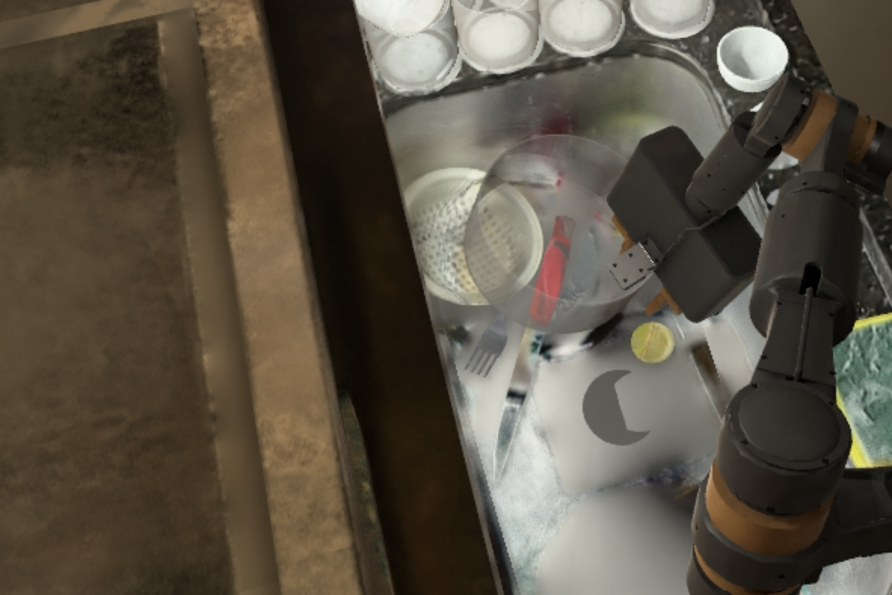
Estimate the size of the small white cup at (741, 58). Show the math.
Real size ≈ 6.4 cm
Opposite edges: (717, 58), (787, 58)
Size in the image = 787 - 717 = 70 px
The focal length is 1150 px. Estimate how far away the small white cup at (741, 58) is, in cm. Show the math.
Distance = focal length × real size / size in the image = 1150 × 6.4 / 70 = 105.1 cm
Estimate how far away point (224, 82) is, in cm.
46.7
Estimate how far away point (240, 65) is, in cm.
47.1
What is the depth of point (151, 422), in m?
0.412
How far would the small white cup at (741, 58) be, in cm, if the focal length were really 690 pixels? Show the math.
Distance = focal length × real size / size in the image = 690 × 6.4 / 70 = 63.1 cm
